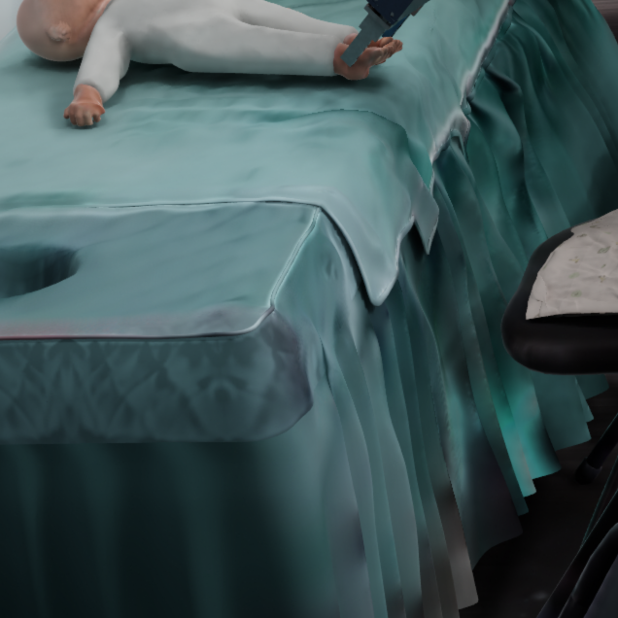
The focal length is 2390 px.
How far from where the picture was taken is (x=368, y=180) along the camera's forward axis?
2.61 m

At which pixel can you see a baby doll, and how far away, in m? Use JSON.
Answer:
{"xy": [173, 17], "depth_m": 2.864}

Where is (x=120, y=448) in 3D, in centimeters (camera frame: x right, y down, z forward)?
(-17.5, 12.9, 222.4)

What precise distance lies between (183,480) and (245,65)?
0.76m

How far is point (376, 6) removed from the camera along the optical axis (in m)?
2.70

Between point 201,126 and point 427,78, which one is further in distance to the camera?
point 427,78

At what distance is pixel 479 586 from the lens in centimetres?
300.9

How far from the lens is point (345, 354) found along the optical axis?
2.41 meters

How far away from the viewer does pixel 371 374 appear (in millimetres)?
2500

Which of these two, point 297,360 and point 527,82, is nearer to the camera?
point 297,360

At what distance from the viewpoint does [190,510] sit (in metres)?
2.22

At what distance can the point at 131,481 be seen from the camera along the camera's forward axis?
2.23 meters

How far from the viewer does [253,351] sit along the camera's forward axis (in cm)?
218.7

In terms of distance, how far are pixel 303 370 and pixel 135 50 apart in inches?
30.42

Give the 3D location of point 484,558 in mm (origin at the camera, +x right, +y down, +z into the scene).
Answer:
(225, 320, 3073)

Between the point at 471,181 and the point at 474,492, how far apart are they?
0.41 meters

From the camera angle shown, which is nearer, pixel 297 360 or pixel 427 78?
pixel 297 360

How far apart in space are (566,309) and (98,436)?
68.0 cm

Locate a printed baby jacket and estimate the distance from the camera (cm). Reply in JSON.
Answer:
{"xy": [597, 262], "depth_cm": 276.8}
